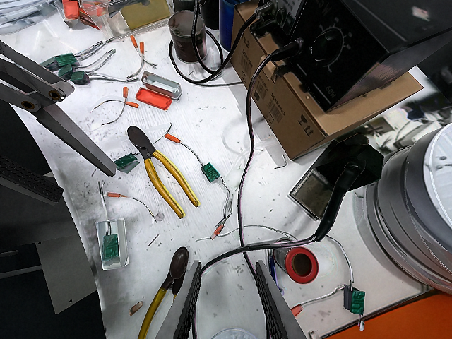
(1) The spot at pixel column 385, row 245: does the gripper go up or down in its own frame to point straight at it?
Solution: Down
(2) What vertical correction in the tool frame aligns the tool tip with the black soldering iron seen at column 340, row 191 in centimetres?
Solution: Up 7.4 centimeters
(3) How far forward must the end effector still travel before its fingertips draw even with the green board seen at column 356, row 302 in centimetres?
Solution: 7.7 centimeters
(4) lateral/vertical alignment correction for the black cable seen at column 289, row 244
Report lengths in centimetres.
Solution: Right 6.9 centimeters and up 1.8 centimeters
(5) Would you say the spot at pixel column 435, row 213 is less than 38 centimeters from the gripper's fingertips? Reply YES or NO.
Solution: YES
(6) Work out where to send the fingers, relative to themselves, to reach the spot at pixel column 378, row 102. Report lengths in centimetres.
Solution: Right 20.4 centimeters, up 19.4 centimeters and forward 4.2 centimeters
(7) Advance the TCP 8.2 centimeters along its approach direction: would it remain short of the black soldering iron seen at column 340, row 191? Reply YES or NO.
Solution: NO
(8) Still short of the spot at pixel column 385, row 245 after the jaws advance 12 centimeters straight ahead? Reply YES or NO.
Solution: NO
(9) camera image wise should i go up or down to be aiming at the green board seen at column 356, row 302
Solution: Down
